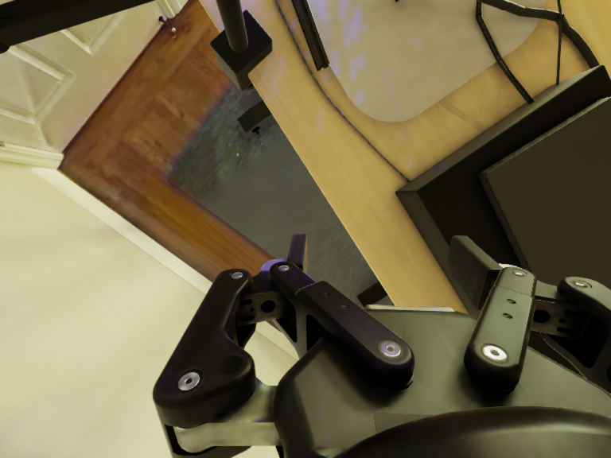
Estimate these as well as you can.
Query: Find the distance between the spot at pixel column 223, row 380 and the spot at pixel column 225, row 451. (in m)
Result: 0.023 meters
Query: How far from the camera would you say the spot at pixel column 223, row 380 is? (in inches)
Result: 2.6 inches
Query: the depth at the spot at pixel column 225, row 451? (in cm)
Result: 7.3 centimeters
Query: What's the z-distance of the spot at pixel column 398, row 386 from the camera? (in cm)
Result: 6.7 centimeters
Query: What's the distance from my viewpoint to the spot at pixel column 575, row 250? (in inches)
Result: 17.2 inches
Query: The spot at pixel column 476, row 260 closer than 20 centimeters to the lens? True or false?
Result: true
